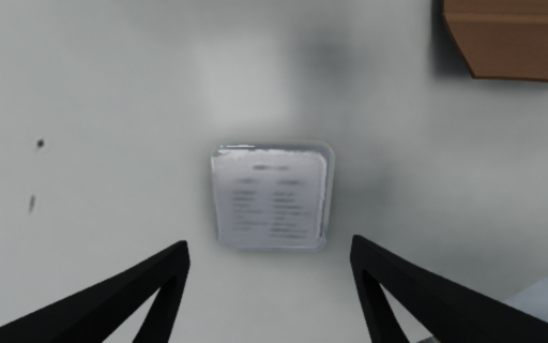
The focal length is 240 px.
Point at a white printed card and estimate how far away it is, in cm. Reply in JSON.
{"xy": [259, 194], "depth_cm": 14.0}
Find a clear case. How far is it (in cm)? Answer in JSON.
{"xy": [330, 155], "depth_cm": 13.4}
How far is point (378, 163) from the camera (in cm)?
15.2
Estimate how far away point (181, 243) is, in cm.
10.1
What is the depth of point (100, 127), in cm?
14.9
